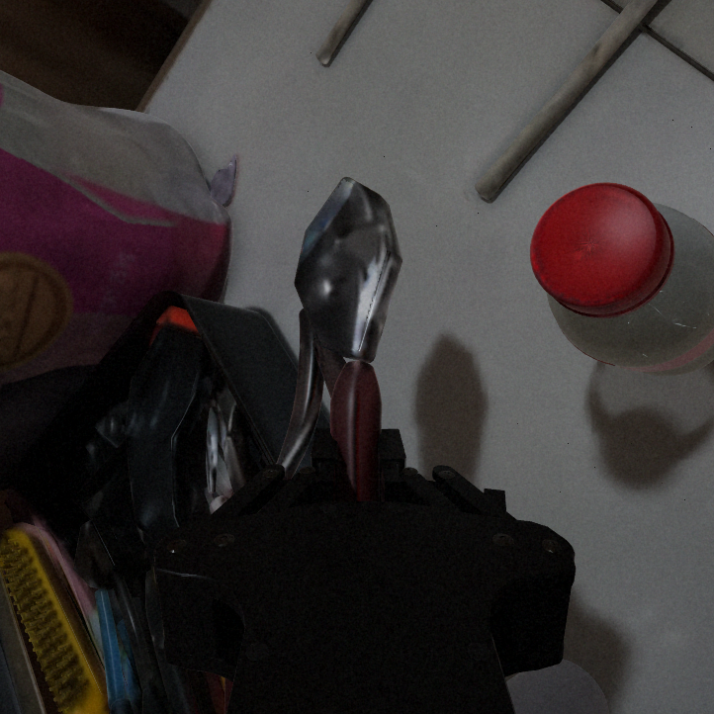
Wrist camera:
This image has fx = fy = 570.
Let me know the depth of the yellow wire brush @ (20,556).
Approximately 0.400 metres

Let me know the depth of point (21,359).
Approximately 0.332 metres

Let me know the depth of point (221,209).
Approximately 0.440 metres

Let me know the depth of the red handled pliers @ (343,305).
Approximately 0.193 metres

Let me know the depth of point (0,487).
Approximately 0.430 metres

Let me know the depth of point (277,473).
Approximately 0.159 metres

